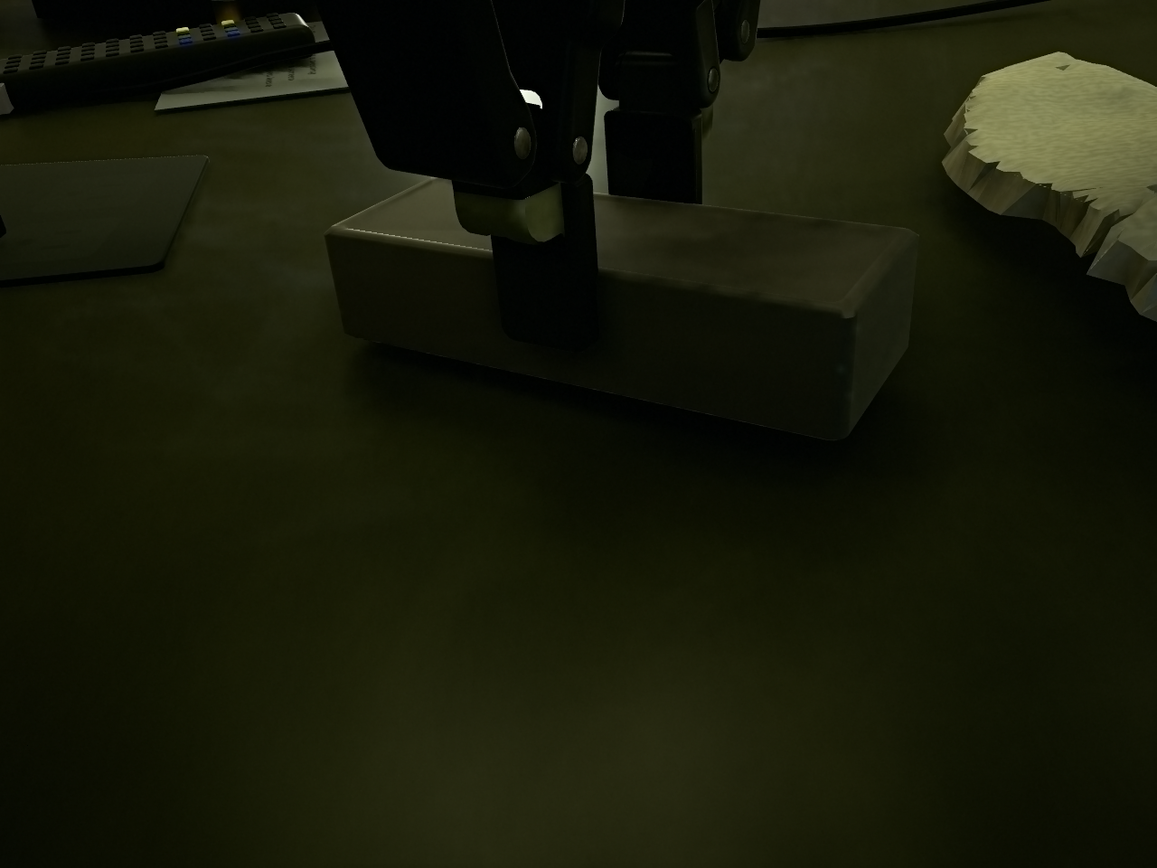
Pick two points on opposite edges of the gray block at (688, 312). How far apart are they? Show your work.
True span ~ 13.2 cm
Edge pixels: (331, 272), (909, 338)
Span in pixels = sqrt((909 - 331)**2 + (338 - 272)**2) = 582 px
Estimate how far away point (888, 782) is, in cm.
14.6
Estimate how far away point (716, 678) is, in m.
0.164
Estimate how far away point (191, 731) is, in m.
0.161
